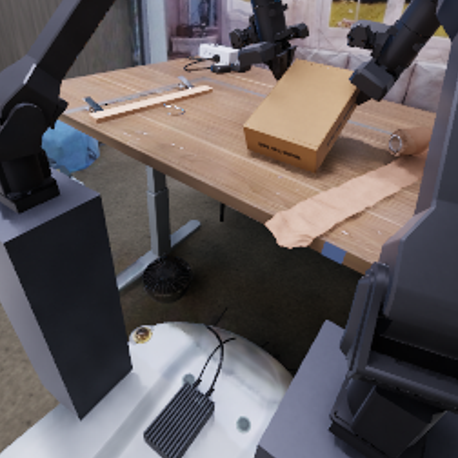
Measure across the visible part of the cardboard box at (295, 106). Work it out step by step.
Physical size ≈ 15.4 cm
Endpoints: (271, 91), (339, 134)
Apparent size = √((339 - 271)² + (134 - 91)²) = 80 px
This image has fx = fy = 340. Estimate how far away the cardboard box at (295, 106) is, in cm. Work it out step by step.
Distance = focal length × physical size / apparent size = 340 × 15.4 / 80 = 65.5 cm
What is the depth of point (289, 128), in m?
0.590
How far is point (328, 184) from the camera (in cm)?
57.7
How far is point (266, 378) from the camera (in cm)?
80.7
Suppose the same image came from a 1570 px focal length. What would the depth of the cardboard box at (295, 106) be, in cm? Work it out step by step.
Distance = focal length × physical size / apparent size = 1570 × 15.4 / 80 = 302.2 cm
